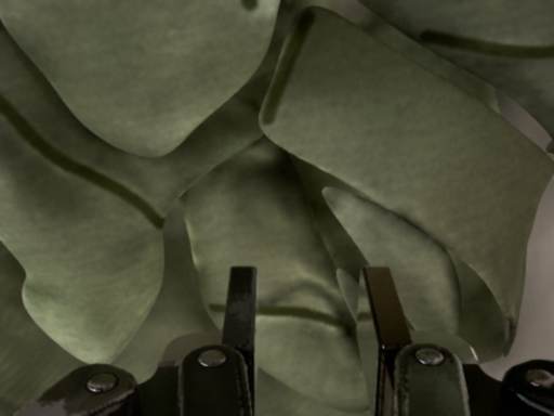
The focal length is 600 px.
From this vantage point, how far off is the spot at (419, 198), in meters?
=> 0.162 m
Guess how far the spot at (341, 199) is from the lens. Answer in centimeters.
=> 17.2 cm
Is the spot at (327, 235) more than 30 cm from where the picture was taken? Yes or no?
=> no
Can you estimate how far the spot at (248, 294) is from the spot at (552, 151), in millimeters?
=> 112 mm
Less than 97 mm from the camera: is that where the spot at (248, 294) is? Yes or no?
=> no
